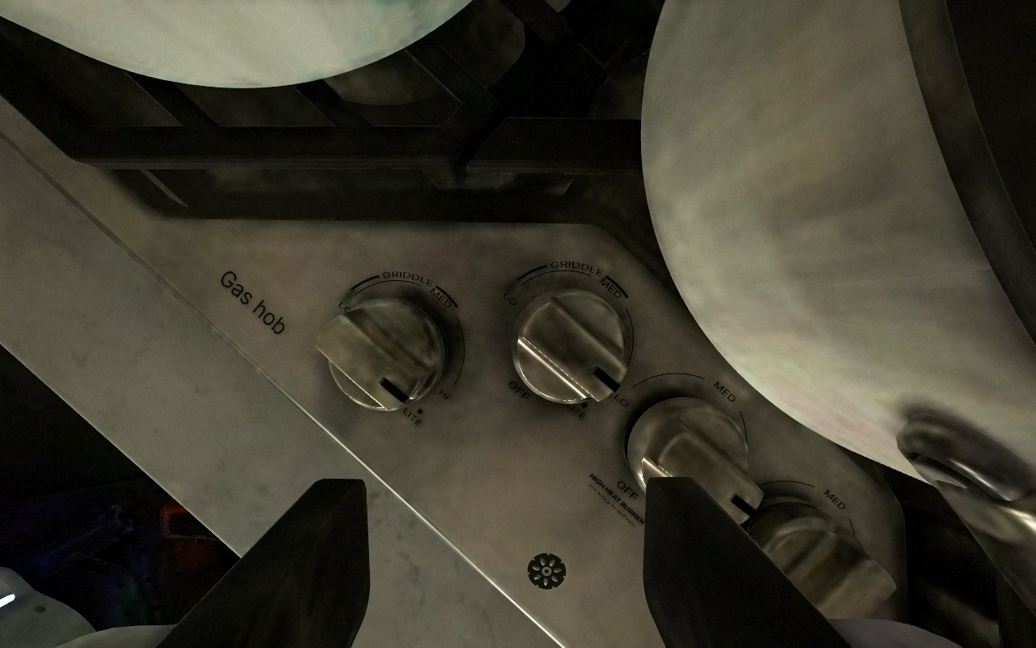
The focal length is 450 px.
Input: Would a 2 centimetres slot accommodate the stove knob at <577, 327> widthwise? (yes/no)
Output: no
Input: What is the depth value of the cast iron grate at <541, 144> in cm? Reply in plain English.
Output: The depth is 15.0 centimetres.
